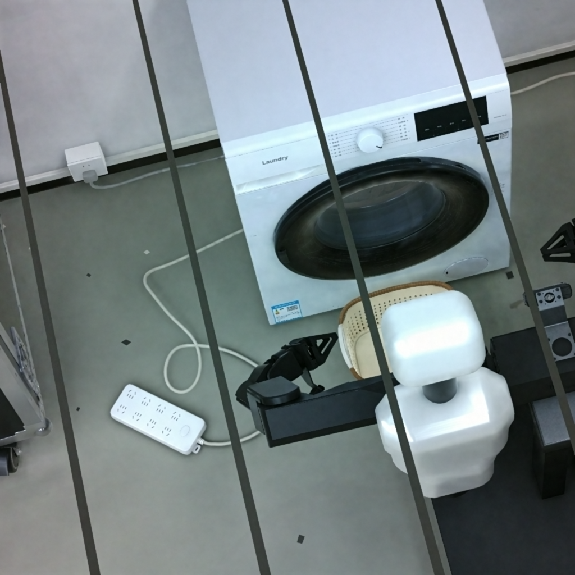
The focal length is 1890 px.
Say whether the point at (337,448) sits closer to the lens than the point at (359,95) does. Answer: No
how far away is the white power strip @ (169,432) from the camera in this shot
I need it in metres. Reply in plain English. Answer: Maybe 4.48 m.
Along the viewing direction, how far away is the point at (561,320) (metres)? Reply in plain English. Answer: Depth: 3.75 m.
